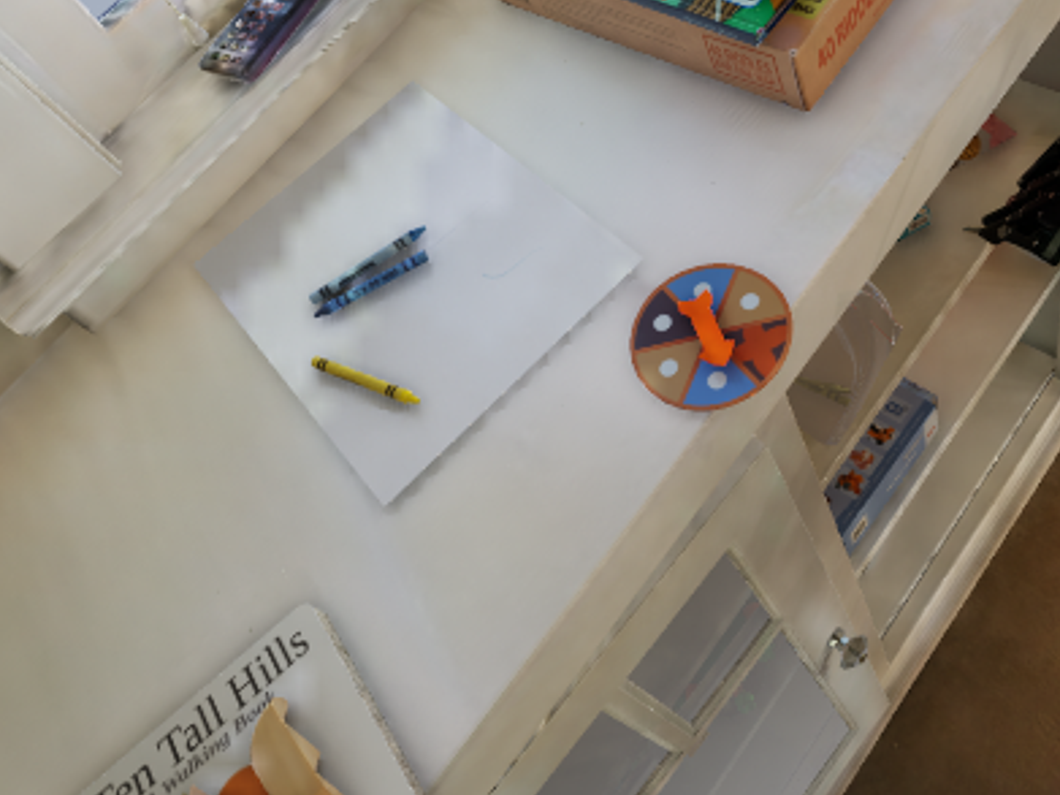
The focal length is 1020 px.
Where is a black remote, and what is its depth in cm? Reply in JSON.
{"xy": [242, 63], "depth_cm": 72.6}
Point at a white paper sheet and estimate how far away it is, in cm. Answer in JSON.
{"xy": [451, 305], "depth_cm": 66.8}
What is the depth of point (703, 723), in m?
0.830
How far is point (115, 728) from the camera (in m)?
0.577
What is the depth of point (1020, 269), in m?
1.309
